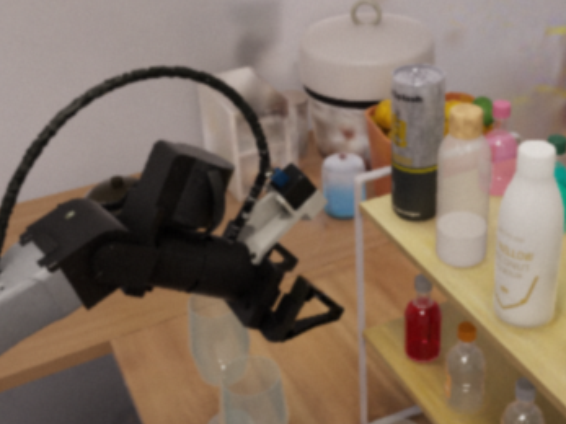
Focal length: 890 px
What is the direct line distance between the white round container @ column 382, row 44 and the silver black drink can @ column 411, row 145?
~75 cm

The surface at column 473, row 116 to the small red syrup bottle @ column 423, row 317, how far?
~27 cm

Where along the depth axis is the white round container @ column 382, row 44, counting from the camera?
~157 cm

Where along the depth axis is the surface at column 335, row 245, counting from the camera?
~150 cm

checking depth order, the surface at column 196, row 247 or the small red syrup bottle @ column 423, row 317 nearer the camera?
the surface at column 196, row 247

How far off is the silver black drink can @ column 411, row 145 from whoever took this picture?
~86 cm

